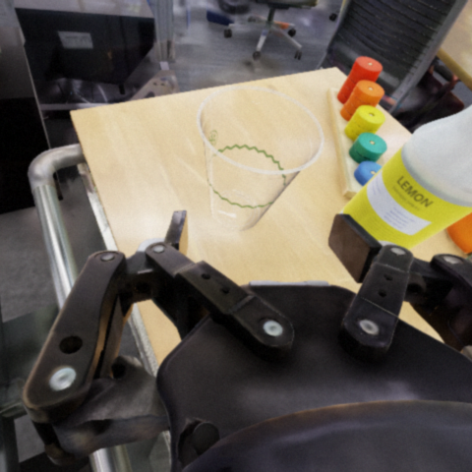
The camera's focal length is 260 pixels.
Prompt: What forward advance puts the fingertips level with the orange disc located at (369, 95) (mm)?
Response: I'd say 226mm.

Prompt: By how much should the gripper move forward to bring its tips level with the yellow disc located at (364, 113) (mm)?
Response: 210mm.

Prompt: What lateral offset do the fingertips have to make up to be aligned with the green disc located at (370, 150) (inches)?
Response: Estimate: 6.5in to the right.

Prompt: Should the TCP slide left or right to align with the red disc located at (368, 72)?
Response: Right, that's it.

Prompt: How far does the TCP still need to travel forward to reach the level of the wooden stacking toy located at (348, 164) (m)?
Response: Looks like 0.173m.

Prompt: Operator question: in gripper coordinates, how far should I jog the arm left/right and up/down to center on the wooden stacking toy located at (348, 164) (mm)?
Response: You'd move 145mm to the right and 13mm down.

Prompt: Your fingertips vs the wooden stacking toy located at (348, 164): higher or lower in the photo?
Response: In the photo, the fingertips appear lower than the wooden stacking toy located at (348, 164).

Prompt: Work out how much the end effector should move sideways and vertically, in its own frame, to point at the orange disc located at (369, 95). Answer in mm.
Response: It's 179mm to the right and 62mm up in the gripper's frame.

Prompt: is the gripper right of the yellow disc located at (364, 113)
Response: no

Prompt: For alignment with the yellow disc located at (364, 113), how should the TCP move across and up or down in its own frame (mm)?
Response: It's 169mm to the right and 42mm up.

